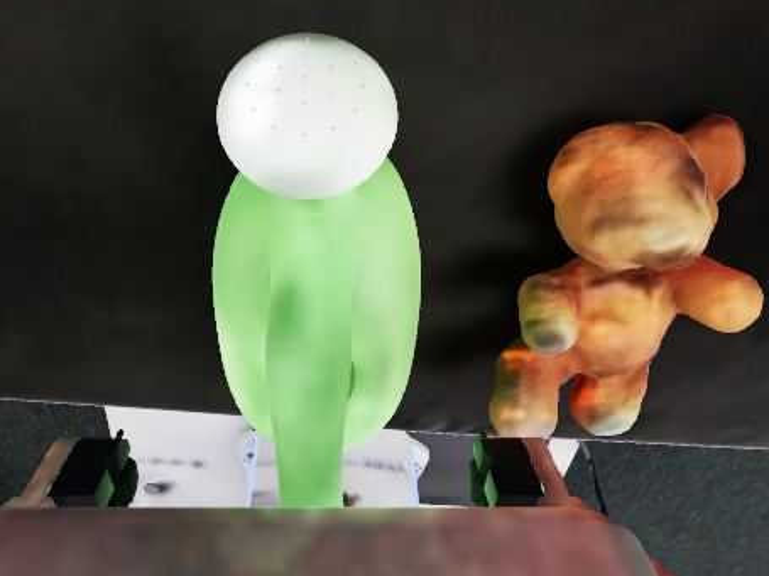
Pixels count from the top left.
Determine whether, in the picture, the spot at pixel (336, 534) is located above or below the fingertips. Below.
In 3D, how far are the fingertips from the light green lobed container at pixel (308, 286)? 1.6 in.
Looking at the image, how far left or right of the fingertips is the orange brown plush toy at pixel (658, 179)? Right 4.4 in.
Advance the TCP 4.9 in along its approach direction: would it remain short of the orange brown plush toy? No.
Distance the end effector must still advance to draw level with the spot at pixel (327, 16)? 4.7 in.
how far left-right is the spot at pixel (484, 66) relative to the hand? Right 2.4 in.
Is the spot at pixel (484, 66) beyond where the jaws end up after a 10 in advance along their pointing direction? No.
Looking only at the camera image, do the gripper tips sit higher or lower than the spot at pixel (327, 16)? Lower.
